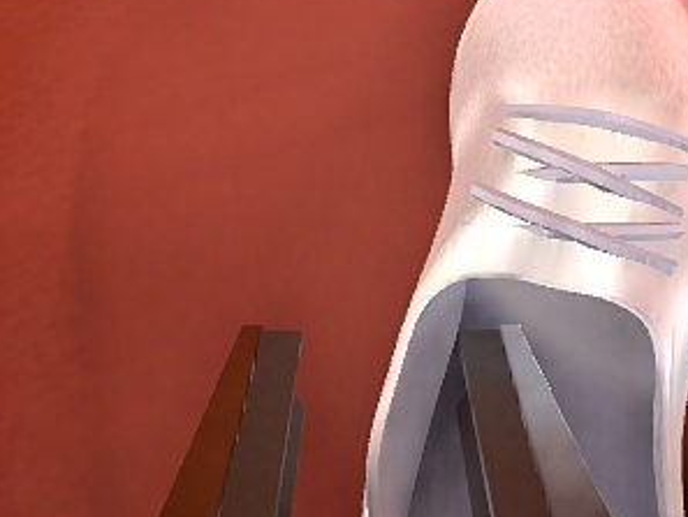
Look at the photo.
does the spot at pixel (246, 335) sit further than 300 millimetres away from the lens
Nope

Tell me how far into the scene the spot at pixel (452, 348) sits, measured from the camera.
200 millimetres

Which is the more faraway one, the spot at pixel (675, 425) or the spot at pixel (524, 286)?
The spot at pixel (524, 286)

